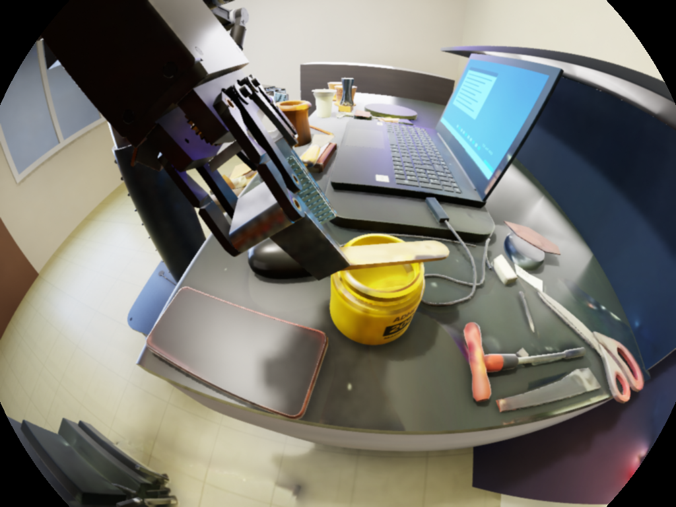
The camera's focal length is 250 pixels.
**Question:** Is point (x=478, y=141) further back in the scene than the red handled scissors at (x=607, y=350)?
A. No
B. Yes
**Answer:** B

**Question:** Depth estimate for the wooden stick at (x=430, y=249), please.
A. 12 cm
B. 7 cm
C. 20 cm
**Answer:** C

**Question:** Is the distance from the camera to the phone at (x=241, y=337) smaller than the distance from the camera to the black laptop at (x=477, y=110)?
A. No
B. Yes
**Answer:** B

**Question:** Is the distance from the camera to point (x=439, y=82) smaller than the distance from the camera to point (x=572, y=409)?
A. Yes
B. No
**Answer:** B

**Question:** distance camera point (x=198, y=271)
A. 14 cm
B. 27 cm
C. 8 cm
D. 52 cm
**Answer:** B

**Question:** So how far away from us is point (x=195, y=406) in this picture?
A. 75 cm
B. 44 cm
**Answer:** A

